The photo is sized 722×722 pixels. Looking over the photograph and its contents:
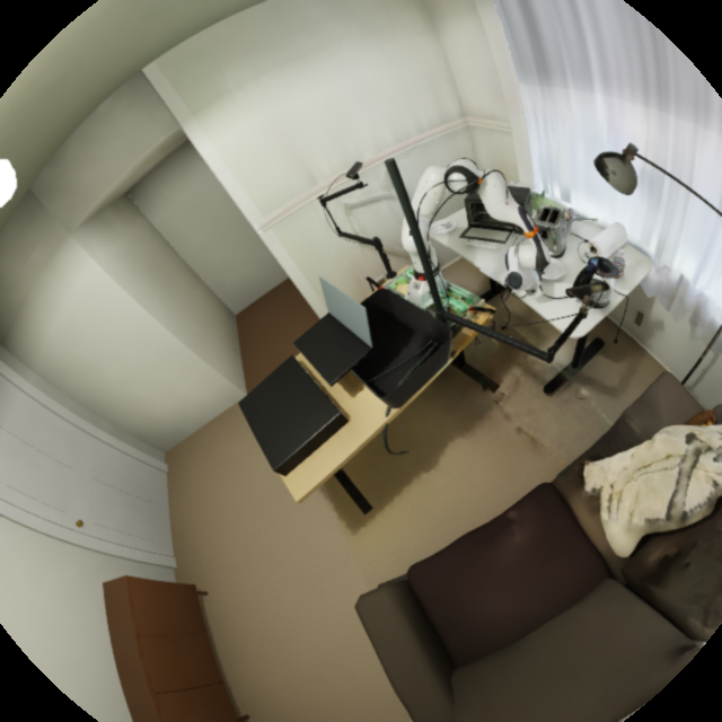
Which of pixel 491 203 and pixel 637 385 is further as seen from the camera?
pixel 637 385

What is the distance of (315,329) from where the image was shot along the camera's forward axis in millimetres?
1338

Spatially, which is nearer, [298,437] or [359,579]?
[298,437]

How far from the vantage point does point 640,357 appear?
147.1 cm

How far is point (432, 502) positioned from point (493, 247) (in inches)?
57.49

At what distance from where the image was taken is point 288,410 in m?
1.263

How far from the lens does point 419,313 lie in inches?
48.89

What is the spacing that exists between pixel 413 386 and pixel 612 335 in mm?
1664

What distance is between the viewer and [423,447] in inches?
71.91

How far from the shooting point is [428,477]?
5.594 ft

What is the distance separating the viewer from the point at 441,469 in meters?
1.700

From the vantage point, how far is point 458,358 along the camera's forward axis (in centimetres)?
186.7

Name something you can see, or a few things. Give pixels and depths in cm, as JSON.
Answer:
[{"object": "paper towel roll", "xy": [605, 244], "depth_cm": 109.9}, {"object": "laptop", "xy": [340, 341], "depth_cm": 124.6}, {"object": "lamp", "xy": [612, 167], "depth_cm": 67.2}]

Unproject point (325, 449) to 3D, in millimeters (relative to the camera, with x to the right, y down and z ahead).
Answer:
(-143, 357, 1200)

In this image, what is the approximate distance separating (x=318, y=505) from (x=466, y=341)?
1405mm

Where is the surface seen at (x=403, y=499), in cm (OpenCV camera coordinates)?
(25.1, 82.0, 168.7)

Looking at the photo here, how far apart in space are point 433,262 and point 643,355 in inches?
65.27

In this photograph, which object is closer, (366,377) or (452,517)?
(366,377)
